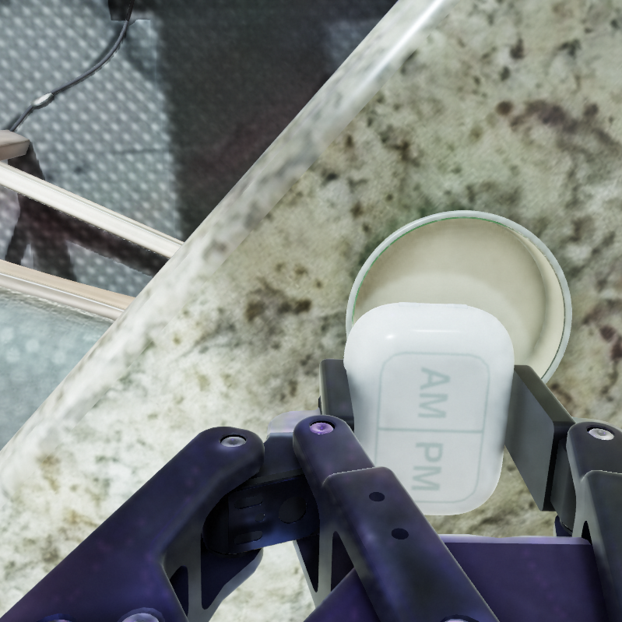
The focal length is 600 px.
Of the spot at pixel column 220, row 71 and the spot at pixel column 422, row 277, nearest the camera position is the spot at pixel column 422, row 277.
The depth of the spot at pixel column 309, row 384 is 0.22 metres.
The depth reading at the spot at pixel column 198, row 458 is 0.11 metres.
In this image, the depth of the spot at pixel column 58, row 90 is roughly 1.12 metres.
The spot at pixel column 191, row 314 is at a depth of 0.22 metres.
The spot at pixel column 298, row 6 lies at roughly 1.06 metres from the camera.
